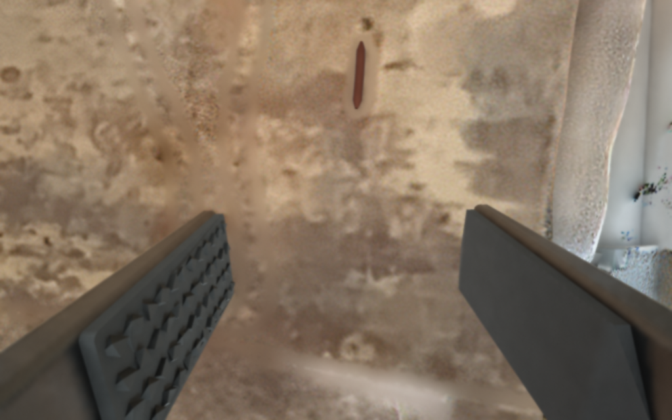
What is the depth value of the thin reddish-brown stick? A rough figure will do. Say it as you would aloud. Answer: sixteen centimetres
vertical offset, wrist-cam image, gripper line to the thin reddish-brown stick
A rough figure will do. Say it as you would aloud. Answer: up: six centimetres
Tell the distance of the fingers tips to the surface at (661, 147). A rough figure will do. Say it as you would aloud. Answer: twenty-six centimetres
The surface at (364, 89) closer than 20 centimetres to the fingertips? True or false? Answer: true
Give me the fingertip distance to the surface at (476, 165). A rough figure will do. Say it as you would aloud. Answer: ten centimetres
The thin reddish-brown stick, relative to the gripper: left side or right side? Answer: right
